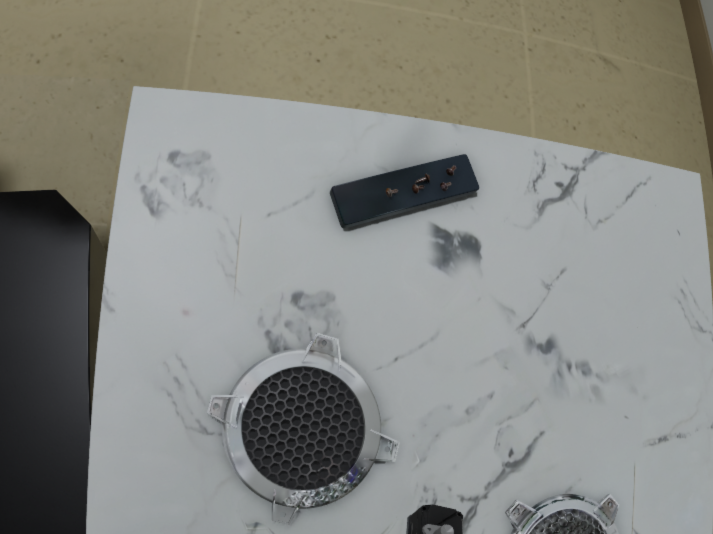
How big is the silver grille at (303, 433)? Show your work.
Real size ≈ 11.5 cm
Edges: (263, 358), (339, 498)
Apparent size = sqrt((339 - 263)^2 + (498 - 358)^2) = 159 px
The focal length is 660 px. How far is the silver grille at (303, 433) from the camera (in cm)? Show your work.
Distance from the camera = focal length * real size / apparent size = 660 * 11.5 / 159 = 47.7 cm
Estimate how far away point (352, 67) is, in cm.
142.2
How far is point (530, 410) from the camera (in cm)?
51.1
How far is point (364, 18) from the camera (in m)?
1.455
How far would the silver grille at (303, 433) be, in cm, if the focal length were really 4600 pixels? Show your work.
Distance from the camera = focal length * real size / apparent size = 4600 * 11.5 / 159 = 332.7 cm
